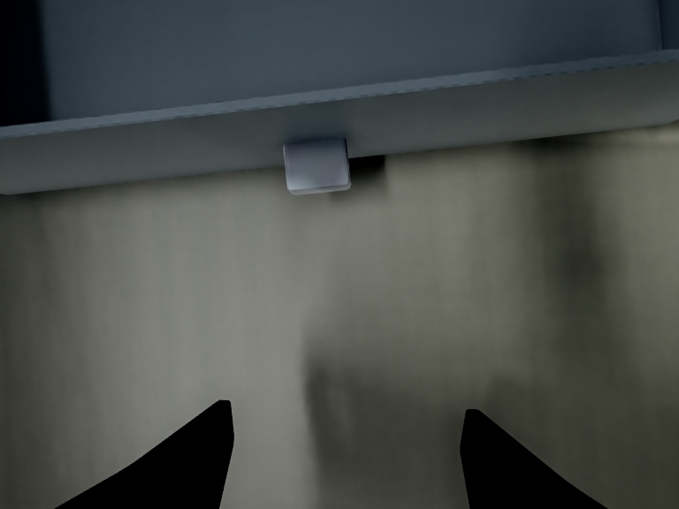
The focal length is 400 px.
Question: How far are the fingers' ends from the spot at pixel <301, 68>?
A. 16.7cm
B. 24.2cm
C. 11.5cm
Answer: C. 11.5cm

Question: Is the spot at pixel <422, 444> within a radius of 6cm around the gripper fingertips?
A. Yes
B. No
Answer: A. Yes

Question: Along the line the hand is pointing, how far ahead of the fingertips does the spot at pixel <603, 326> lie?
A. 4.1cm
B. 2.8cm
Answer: A. 4.1cm

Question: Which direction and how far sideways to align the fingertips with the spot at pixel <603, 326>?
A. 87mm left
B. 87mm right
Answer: B. 87mm right

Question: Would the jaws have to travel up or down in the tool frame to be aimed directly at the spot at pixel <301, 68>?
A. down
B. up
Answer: B. up

